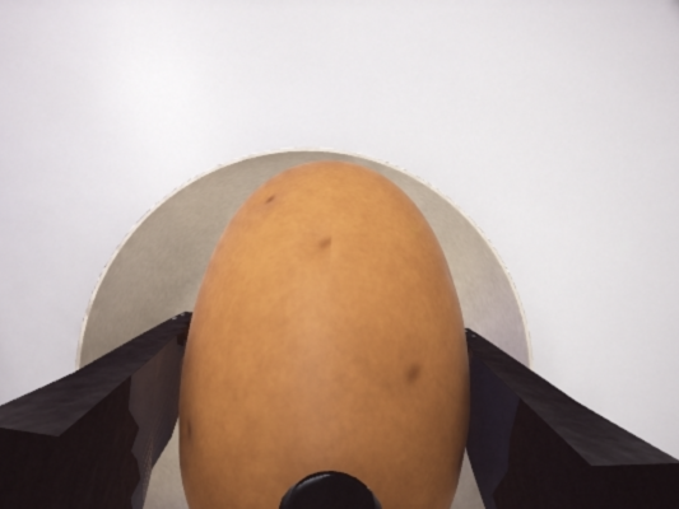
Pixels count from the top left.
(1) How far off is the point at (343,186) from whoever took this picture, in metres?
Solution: It's 0.122 metres away.
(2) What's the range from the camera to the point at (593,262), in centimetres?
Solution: About 25.4 centimetres.
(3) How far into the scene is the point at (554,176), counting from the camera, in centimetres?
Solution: Around 25.6 centimetres.
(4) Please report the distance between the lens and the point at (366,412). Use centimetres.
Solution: Somewhere near 9.8 centimetres.
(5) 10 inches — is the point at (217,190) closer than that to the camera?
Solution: Yep
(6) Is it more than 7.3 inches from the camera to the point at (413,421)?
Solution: Nope
